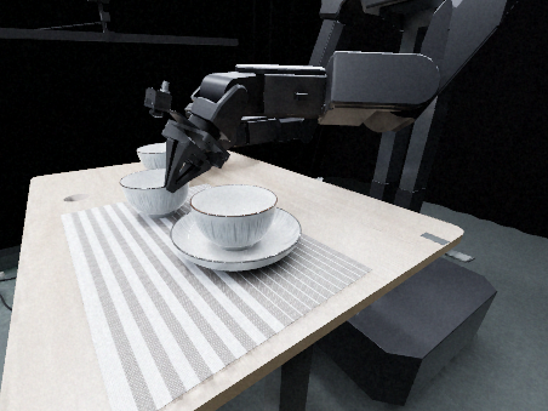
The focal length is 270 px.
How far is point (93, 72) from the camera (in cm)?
145.8
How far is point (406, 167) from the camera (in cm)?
82.5
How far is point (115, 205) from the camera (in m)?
0.538
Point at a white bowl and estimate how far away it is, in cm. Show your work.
Position in the image: (235, 224)
Edges: (194, 218), (274, 218)
Apparent size = 274 - 194 = 80 px
Physical size ≈ 10.0 cm
Distance from the camera = focal length * physical size / apparent size = 270 * 10.0 / 80 = 33.8 cm
